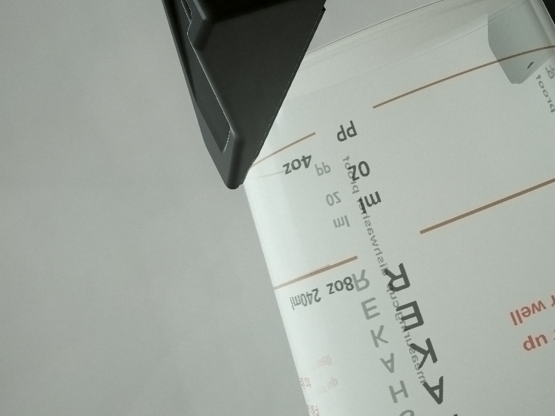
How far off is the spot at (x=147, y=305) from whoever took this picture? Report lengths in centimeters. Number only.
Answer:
33.9
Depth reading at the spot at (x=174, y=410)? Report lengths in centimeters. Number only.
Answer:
33.4
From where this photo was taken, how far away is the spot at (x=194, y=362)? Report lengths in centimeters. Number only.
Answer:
33.6
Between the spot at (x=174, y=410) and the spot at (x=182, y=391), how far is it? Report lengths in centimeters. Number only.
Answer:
0.6
